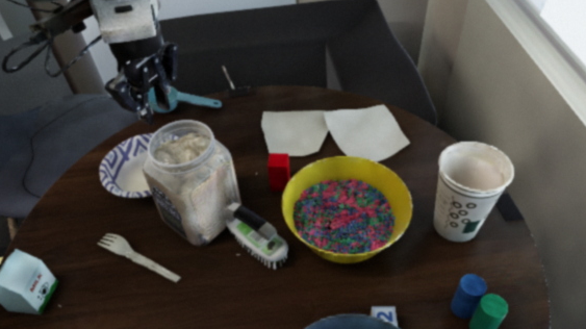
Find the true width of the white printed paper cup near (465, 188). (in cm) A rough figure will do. 8 cm
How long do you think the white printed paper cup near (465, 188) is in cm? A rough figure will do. 14 cm
